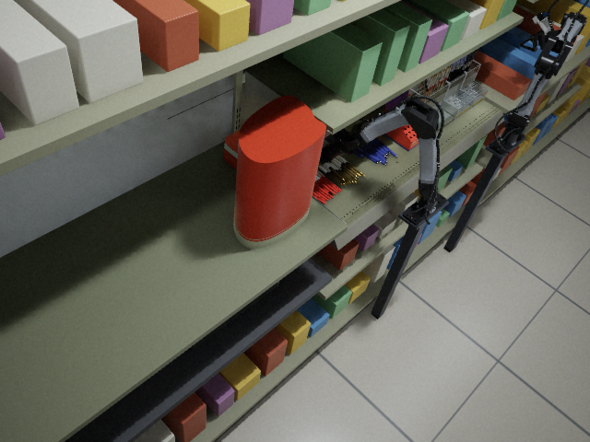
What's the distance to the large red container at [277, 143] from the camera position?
~1.47 meters
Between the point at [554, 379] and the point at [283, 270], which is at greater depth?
the point at [554, 379]
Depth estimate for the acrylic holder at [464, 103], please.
~2.51 meters
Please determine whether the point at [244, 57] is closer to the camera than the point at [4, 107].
no
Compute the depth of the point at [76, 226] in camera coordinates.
~1.65 meters
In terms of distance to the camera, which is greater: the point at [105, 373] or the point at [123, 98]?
the point at [105, 373]
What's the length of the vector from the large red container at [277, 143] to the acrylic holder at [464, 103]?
~1.37 meters
